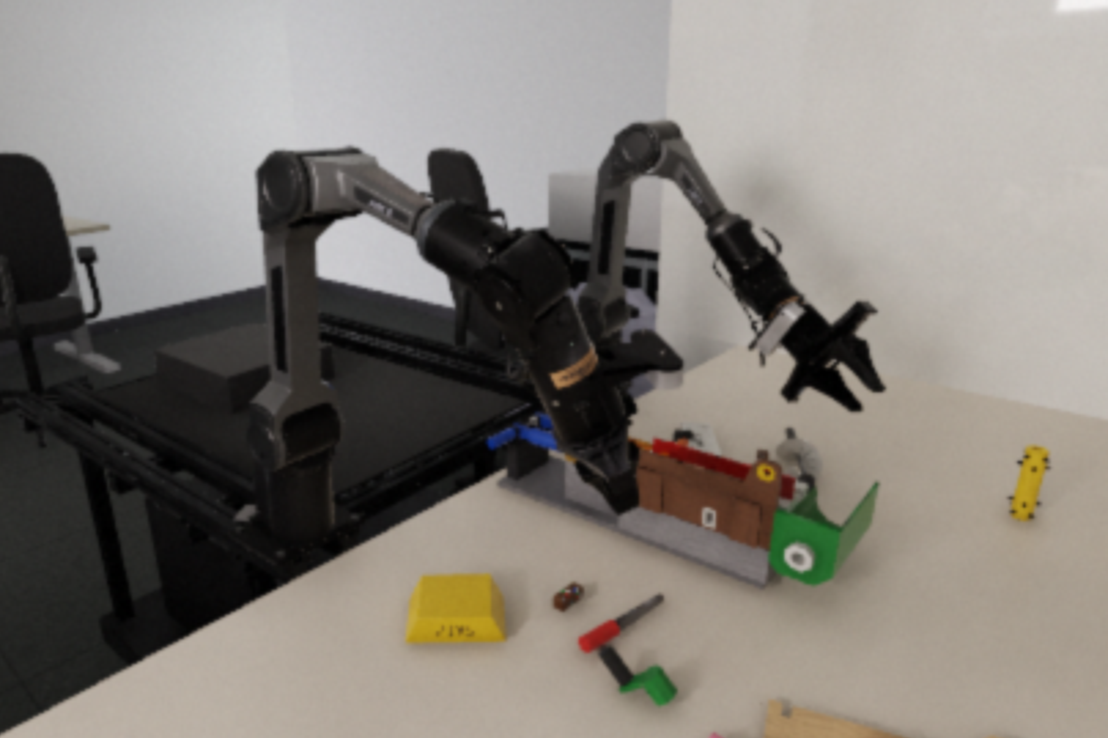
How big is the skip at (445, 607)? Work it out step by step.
True size ≈ 9.6 cm
Edges: (409, 607), (503, 607)
Size in pixels = 503 − 409 = 94 px
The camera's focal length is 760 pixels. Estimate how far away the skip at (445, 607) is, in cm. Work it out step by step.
Distance from the camera = focal length × true size / size in pixels = 760 × 9.6 / 94 = 77.6 cm
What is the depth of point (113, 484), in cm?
113.1
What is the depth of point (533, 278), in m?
0.57
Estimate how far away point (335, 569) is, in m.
0.87
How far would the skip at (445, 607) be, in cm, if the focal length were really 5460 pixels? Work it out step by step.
Distance from the camera = focal length × true size / size in pixels = 5460 × 9.6 / 94 = 557.6 cm
